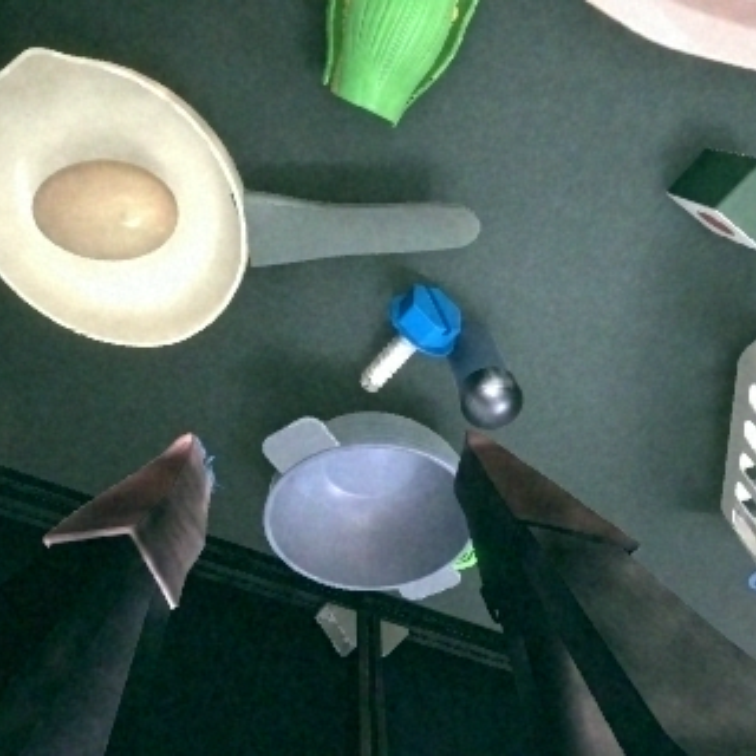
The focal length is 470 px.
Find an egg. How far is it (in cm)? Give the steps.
Location: (81, 192)
Edge pixels: (97, 259), (113, 160)
Size in the image = √((113 - 97)² + (259 - 160)²) = 100 px
Actual size ≈ 4.0 cm
Depth = focal length × actual size / size in the image = 470 × 4.0 / 100 = 18.8 cm
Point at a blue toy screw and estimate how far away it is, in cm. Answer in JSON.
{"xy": [414, 317], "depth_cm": 21.8}
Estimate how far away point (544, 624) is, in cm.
7.4
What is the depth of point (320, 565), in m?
0.29
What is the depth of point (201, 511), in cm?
9.3
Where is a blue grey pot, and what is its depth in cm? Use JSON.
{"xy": [405, 530], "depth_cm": 31.4}
